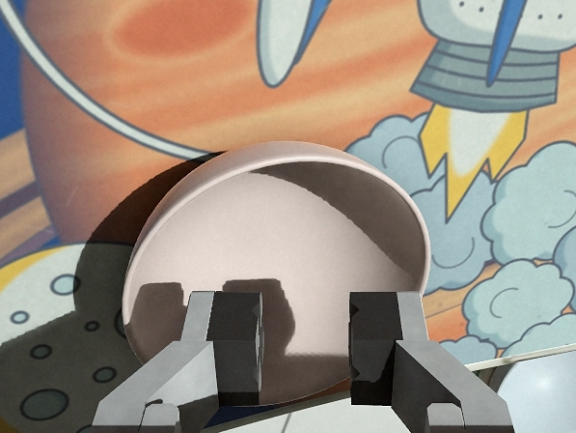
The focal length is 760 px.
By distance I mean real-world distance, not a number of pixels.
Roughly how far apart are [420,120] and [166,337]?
0.291 ft

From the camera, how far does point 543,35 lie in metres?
0.203

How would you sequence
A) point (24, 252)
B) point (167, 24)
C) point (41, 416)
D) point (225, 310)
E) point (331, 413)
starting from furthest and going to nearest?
point (331, 413), point (41, 416), point (24, 252), point (167, 24), point (225, 310)

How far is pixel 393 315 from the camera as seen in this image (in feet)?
0.492

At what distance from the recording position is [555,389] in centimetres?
35.3

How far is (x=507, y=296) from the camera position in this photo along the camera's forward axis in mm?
251

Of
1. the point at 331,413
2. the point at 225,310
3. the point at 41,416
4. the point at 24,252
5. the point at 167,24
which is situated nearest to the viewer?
the point at 225,310

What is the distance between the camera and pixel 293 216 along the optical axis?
0.207 m

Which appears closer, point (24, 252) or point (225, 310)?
point (225, 310)

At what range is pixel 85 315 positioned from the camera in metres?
0.213

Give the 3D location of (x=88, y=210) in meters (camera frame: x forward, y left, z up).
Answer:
(0.197, 0.051, 0.002)

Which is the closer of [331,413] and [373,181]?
[373,181]

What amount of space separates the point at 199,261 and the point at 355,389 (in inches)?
2.69

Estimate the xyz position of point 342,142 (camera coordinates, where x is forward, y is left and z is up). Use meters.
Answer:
(0.205, -0.015, 0.020)

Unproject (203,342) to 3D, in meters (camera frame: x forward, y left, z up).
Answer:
(0.144, 0.016, -0.024)

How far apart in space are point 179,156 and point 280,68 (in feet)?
0.111

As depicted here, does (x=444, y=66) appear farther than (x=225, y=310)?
Yes

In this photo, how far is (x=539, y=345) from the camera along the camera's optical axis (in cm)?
26.8

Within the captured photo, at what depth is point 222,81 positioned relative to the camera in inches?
7.38

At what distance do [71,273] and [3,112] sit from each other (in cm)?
4.8

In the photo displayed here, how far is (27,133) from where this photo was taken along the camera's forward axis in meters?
0.182

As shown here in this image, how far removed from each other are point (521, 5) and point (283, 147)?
8.0cm
